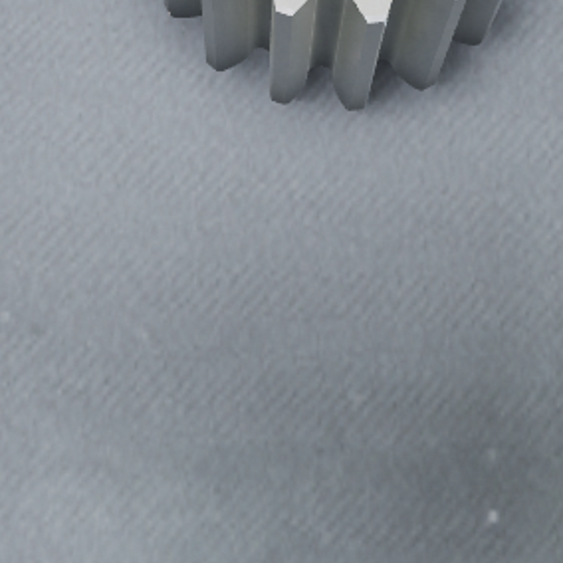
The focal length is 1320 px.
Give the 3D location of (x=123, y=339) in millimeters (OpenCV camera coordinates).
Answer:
(-17, 6, 144)

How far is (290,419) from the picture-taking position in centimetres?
14.2

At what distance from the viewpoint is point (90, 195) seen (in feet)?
0.483

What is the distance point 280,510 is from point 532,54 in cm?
5.9

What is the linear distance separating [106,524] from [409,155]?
0.053 m

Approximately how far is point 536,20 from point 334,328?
4.4cm

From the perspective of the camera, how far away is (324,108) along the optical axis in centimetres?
15.0

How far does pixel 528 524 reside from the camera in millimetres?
140

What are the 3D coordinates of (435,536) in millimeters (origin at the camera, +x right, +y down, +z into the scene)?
(16, 27, 140)

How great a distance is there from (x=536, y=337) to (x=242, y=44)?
46 mm

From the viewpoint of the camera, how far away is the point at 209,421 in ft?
0.465

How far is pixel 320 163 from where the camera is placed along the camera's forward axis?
149mm

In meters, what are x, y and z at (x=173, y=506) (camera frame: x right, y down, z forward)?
(-0.011, 0.024, 0.140)

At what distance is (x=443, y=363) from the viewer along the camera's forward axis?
0.144 m

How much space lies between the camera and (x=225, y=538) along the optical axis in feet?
0.456

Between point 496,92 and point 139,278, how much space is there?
0.046 metres

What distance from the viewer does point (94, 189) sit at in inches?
5.80
